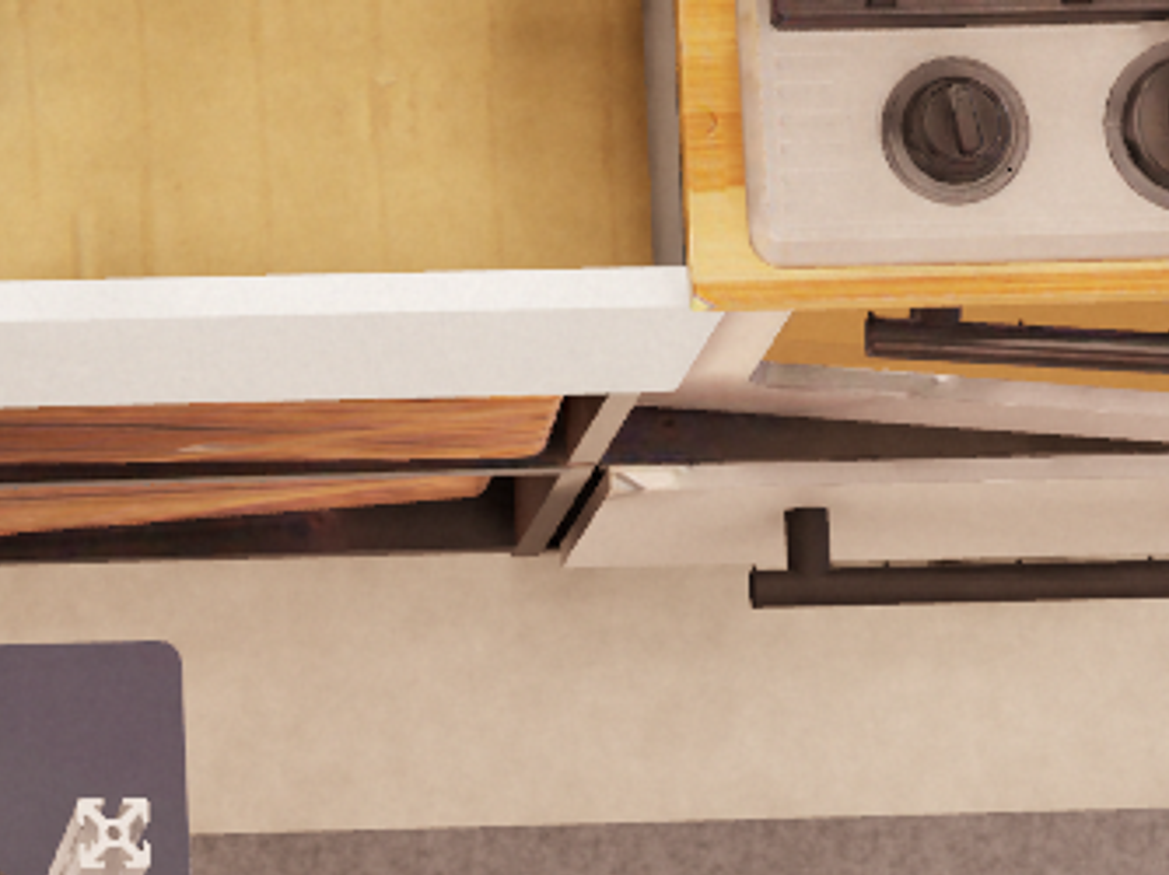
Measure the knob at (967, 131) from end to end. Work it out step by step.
Real size ≈ 3.6 cm
Edge pixels: (899, 131), (1010, 131)
Size in the image = 1010 - 899 = 111 px
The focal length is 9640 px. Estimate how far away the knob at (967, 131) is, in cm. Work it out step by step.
Distance from the camera = focal length * real size / size in the image = 9640 * 3.6 / 111 = 312.6 cm
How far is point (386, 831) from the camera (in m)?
3.645
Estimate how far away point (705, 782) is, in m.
3.661
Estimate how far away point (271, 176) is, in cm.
323.8
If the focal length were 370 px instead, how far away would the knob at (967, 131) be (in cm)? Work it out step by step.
Distance from the camera = focal length * real size / size in the image = 370 * 3.6 / 111 = 12.0 cm
